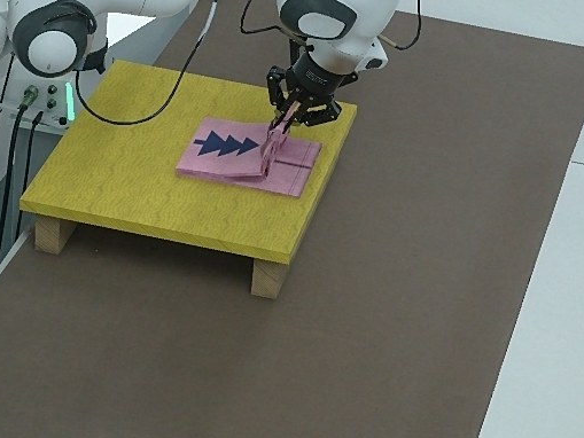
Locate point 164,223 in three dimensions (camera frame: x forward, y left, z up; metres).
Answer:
(3.245, 0.199, -0.006)

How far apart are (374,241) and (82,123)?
529 mm

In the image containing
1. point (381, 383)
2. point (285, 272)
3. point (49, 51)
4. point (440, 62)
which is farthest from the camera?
point (440, 62)

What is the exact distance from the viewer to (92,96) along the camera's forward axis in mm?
3559

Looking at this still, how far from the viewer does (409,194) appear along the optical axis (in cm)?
357.6

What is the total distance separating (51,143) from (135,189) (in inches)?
25.74

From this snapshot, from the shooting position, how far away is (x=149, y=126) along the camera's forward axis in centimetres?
349.1

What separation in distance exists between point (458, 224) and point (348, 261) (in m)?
0.235

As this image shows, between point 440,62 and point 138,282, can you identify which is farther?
point 440,62

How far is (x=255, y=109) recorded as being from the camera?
11.706 feet

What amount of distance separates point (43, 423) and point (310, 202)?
61.7 cm

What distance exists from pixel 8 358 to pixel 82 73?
0.900 m

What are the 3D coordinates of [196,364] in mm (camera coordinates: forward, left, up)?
(3119, 143, -218)

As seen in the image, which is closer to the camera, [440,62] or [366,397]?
[366,397]

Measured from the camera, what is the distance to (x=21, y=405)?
300.2 cm

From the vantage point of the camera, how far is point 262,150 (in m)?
3.384

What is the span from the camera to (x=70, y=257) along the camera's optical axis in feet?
10.926

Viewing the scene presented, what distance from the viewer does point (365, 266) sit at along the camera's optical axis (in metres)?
3.377

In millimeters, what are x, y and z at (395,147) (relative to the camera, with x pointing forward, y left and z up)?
(3706, -184, 128)

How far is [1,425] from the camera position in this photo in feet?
9.708

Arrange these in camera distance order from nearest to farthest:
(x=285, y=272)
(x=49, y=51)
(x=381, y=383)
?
(x=49, y=51) < (x=381, y=383) < (x=285, y=272)

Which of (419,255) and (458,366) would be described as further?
(419,255)

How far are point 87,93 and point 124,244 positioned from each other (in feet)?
1.926
